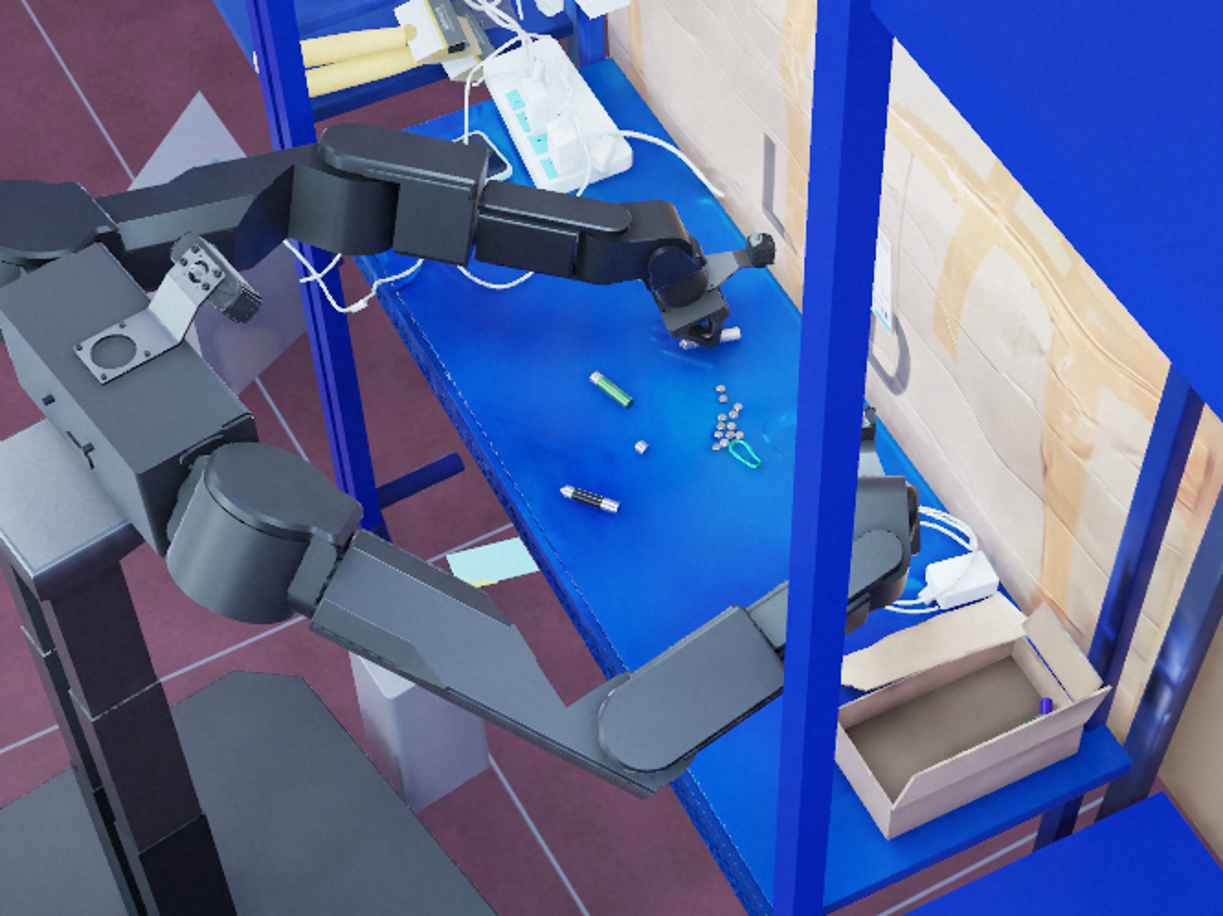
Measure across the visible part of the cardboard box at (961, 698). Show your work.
True span ≈ 17.9 cm
Opposite edges: (925, 620), (1002, 787)
Span in the image = √((1002 - 925)² + (787 - 620)²) = 184 px
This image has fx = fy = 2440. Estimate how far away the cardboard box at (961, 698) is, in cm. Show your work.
Distance = focal length · true span / span in the image = 2440 · 17.9 / 184 = 237.4 cm
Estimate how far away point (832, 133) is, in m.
1.404
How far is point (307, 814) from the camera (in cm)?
292.9
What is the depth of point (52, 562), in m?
2.111
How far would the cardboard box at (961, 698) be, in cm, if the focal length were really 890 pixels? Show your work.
Distance = focal length · true span / span in the image = 890 · 17.9 / 184 = 86.6 cm
